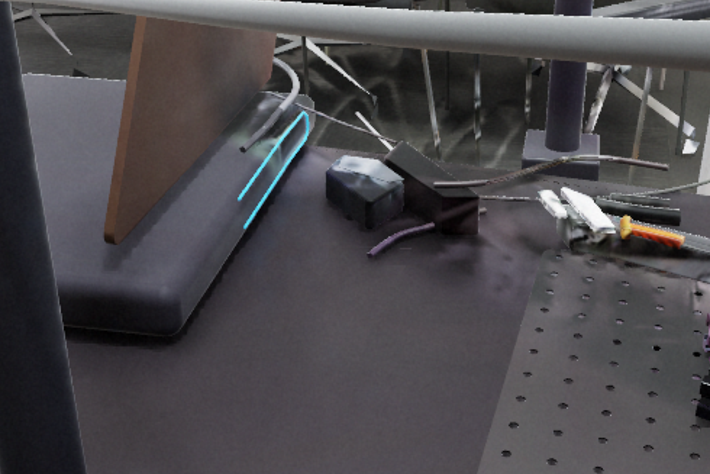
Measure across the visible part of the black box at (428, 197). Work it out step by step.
Physical size ~ 4.3 cm
Opposite edges: (416, 215), (447, 172)
Size in pixels = sqrt((447 - 416)**2 + (215 - 172)**2) = 53 px
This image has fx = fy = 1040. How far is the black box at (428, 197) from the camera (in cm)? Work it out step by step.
Distance = focal length * physical size / size in pixels = 1040 * 4.3 / 53 = 84.4 cm
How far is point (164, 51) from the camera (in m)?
0.726
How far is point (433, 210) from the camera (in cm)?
82.3
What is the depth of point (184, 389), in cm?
63.8
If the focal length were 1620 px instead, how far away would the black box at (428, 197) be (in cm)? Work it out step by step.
Distance = focal length * physical size / size in pixels = 1620 * 4.3 / 53 = 131.4 cm
